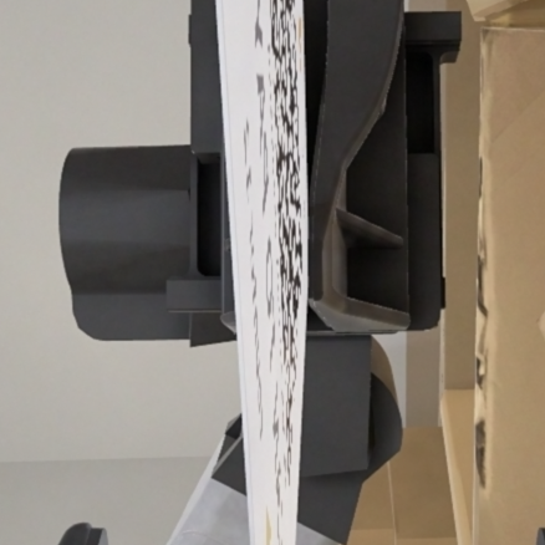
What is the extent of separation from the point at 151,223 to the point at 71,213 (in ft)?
0.093

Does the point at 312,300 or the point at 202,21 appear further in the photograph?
the point at 202,21

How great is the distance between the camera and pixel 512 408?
2.745 ft

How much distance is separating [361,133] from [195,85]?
67mm

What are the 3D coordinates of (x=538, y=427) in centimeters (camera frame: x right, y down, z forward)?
(21.0, 12.2, 83.0)

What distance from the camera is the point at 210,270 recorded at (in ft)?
1.056

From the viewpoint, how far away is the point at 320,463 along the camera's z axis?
38.5 cm

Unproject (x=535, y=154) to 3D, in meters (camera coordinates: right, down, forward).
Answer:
(0.192, -0.086, 0.778)

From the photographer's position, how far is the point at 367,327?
286 mm

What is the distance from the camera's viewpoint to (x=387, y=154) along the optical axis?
0.298 metres

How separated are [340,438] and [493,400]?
48.9cm

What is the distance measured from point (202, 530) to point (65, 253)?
0.115 metres

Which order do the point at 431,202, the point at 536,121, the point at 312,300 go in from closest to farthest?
the point at 312,300 < the point at 431,202 < the point at 536,121

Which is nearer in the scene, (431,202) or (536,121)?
(431,202)

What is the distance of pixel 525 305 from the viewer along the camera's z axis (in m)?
0.811

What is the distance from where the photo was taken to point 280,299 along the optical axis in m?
0.124

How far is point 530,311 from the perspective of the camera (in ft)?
2.660

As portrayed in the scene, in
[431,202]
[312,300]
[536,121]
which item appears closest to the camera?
[312,300]

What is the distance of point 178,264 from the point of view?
387 millimetres

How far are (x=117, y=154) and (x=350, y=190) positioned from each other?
129mm

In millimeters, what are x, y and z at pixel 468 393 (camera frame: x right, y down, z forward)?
(214, 132, 1155)

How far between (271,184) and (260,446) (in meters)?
0.030
